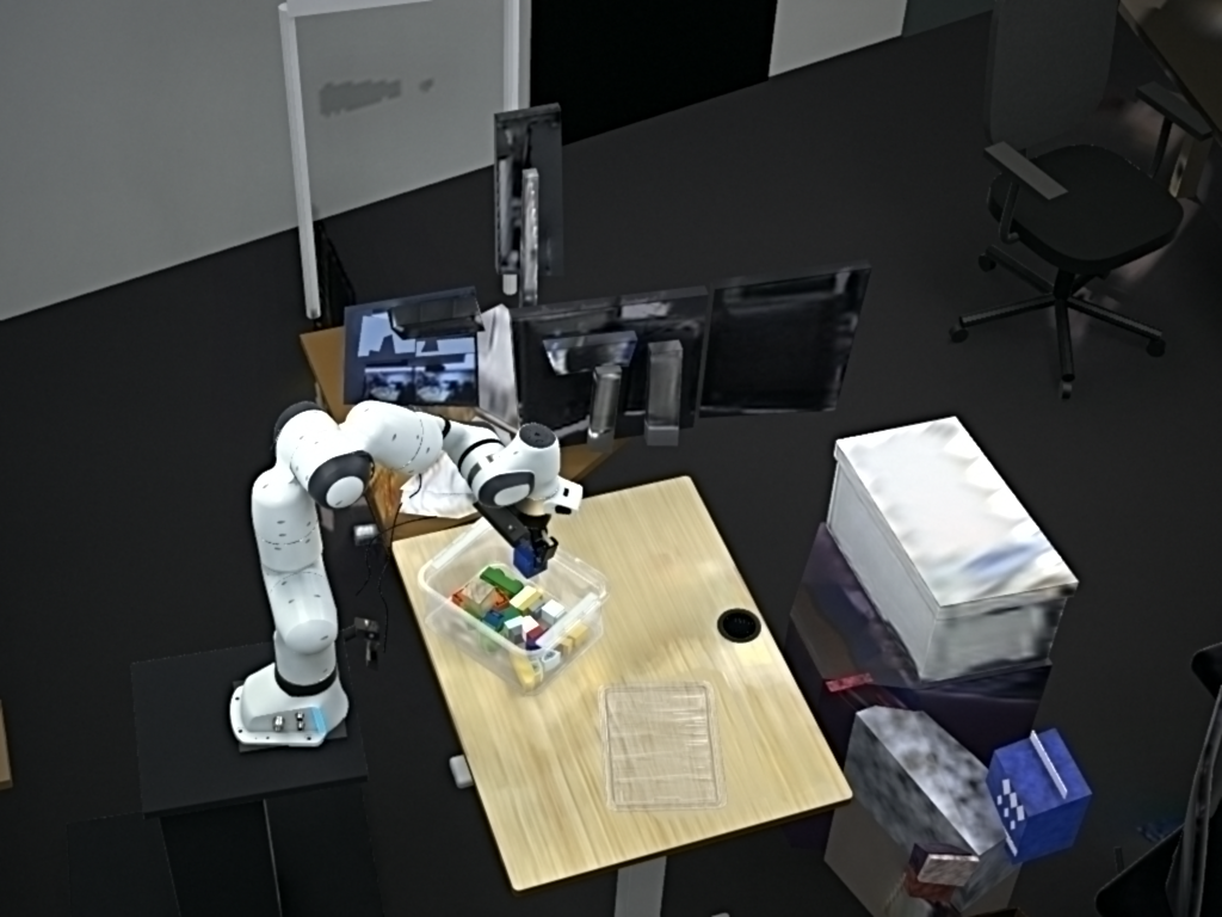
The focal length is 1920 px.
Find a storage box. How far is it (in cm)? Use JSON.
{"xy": [962, 656], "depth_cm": 398.5}
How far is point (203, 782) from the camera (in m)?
3.605
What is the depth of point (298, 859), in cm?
433.0
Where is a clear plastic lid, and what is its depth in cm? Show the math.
Position in the image: (680, 750)
Opposite edges: (601, 750), (720, 742)
Span in the image = sqrt((720 - 601)^2 + (750 - 742)^2) = 119 px
Actual span: about 23.3 cm
Depth = focal length * actual span / span in the image = 1920 * 23.3 / 119 = 375.9 cm
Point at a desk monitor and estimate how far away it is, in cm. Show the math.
Position in the image: (429, 355)
Opposite edges: (343, 348), (477, 348)
Span in the image = 477 - 343 = 134 px
Actual span: about 28.9 cm
Depth = focal length * actual span / span in the image = 1920 * 28.9 / 134 = 414.1 cm
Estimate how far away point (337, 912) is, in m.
4.238
